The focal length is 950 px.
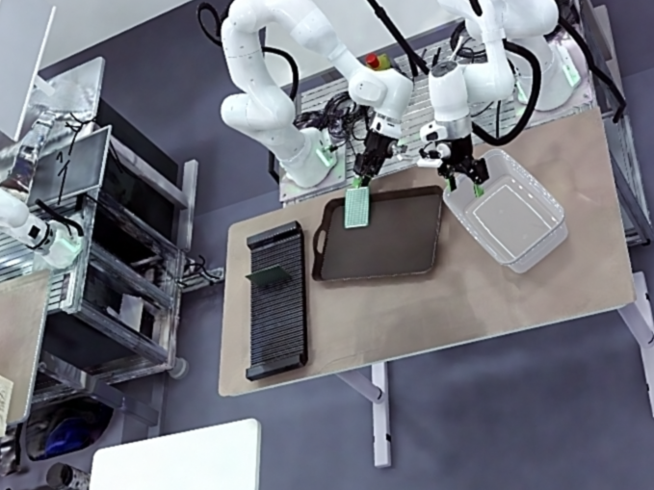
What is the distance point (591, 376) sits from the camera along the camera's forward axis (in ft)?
10.46

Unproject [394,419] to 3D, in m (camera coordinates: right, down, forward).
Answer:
(0.247, 0.640, 3.482)

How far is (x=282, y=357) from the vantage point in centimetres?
269.6

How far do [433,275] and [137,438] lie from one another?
197.4cm

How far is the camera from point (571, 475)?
10.056 feet

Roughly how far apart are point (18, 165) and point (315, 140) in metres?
1.32

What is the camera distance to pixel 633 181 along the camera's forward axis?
3.32 m

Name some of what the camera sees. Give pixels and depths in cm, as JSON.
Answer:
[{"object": "black slotted rack", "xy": [285, 333], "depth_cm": 273.2}, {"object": "green circuit board", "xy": [353, 208], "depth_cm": 283.8}, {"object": "dark brown tray", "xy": [383, 246], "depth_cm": 273.4}]

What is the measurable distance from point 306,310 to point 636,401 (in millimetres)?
1143

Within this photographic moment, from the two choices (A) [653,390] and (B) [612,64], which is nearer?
(A) [653,390]

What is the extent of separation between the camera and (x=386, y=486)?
3.37 metres

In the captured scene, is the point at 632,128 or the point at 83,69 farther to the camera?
the point at 83,69

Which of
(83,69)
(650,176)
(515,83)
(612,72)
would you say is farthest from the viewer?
(83,69)

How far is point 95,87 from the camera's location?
13.175 feet

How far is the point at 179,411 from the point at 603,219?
7.231ft

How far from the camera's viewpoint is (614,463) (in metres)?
3.02

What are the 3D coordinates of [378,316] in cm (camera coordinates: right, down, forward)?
(14.1, 19.8, 263.4)

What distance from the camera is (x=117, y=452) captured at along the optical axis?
2.87 meters
